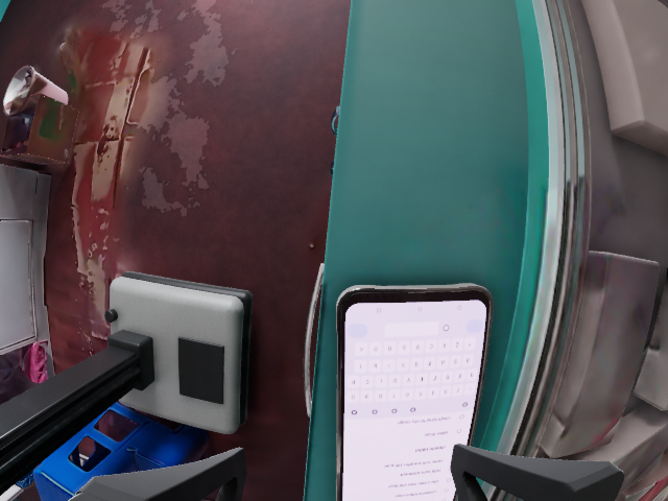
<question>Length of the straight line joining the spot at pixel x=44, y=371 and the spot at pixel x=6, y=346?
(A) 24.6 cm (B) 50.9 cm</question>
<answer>(A) 24.6 cm</answer>
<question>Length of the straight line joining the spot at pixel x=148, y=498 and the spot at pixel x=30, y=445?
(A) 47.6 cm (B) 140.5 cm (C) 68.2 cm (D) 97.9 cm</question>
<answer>(C) 68.2 cm</answer>
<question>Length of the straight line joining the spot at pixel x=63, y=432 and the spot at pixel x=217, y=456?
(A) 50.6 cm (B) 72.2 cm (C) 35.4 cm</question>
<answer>(B) 72.2 cm</answer>
